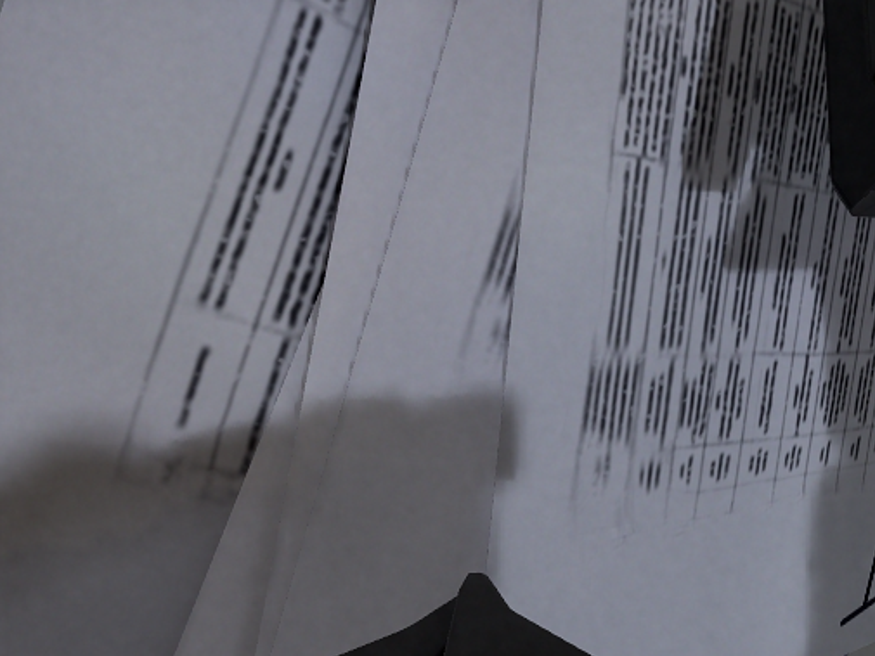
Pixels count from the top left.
### Does the end effector need a leftward or rightward shift to align with point 187,473?
A: left
B: right
A: left

### For a student exercise: find the displacement, in the gripper frame, from the fingertips to the printed sheet at 420,514. (Unit: centimetres)
1.4 cm left, 0.3 cm up and 3.3 cm forward.

### What forward distance along the gripper's axis separates the fingertips from point 274,404?
A: 17.7 cm
B: 8.7 cm
C: 4.2 cm
D: 2.1 cm
D: 2.1 cm

### Ignoring left-right and up-down, how far ahead of the fingers along the tool axis is point 177,440, in centimetres?
1.0 cm.

### How far away does point 187,473 sit from the point where this was shot?
A: 32.7 cm
B: 4.2 cm
C: 16.5 cm
D: 8.3 cm
C: 16.5 cm

